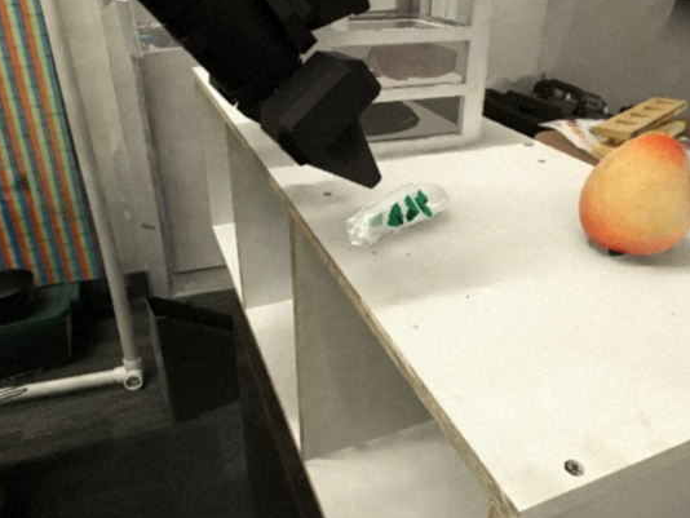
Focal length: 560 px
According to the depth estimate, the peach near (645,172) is 339 mm from the camera.
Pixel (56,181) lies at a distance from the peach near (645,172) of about 1402 mm.
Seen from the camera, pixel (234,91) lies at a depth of 334 mm.
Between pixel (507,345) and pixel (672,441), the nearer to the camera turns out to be pixel (672,441).
